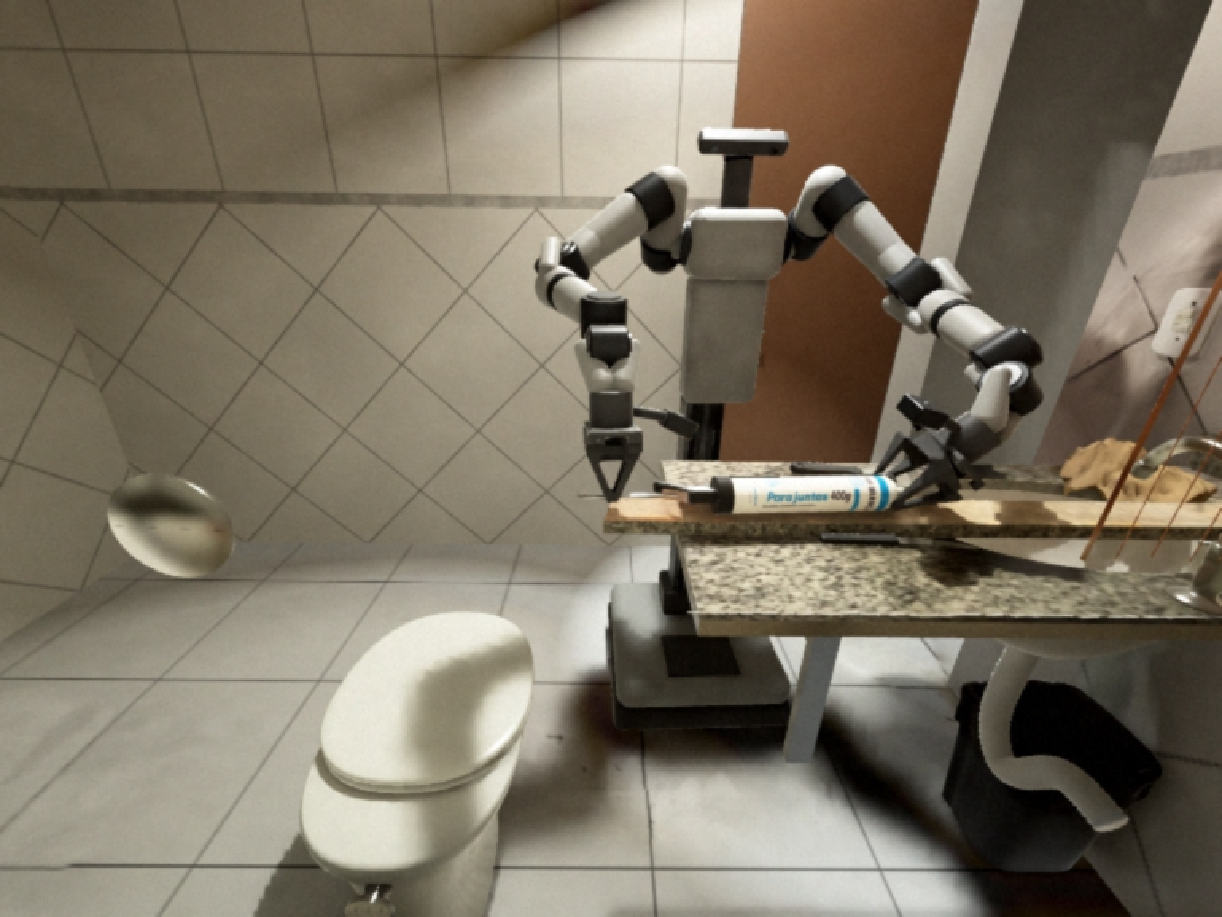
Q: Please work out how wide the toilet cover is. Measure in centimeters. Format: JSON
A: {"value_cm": 39.4}
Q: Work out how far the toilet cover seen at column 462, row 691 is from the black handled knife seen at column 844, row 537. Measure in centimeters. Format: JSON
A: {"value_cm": 79.4}
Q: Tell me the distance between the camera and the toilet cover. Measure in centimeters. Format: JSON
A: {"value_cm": 99.4}
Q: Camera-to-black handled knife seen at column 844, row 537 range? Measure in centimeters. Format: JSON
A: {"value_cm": 63.8}
